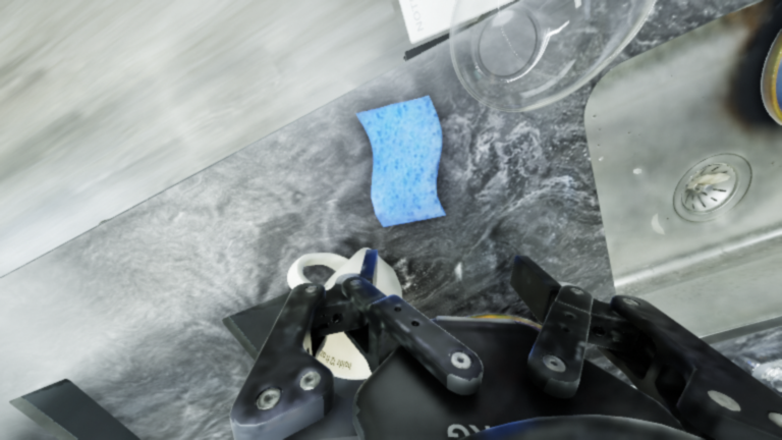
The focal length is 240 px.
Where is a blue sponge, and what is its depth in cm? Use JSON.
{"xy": [400, 163], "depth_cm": 24.2}
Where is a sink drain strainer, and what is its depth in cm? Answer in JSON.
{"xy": [702, 202], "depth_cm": 43.0}
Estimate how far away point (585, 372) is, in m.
0.074
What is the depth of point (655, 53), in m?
0.335
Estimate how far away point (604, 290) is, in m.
0.311
